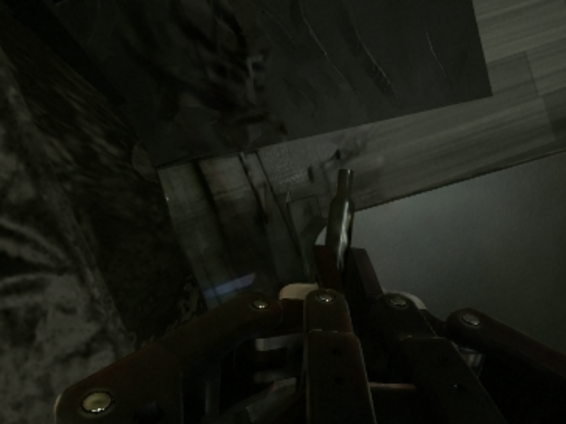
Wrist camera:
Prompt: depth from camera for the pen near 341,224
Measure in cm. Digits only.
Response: 17.1

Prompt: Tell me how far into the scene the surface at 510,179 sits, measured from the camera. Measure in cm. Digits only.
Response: 22.1

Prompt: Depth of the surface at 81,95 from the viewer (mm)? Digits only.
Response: 330

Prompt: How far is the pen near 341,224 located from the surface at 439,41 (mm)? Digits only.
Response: 1170

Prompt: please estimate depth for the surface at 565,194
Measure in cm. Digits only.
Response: 22.5

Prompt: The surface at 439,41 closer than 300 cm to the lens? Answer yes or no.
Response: yes

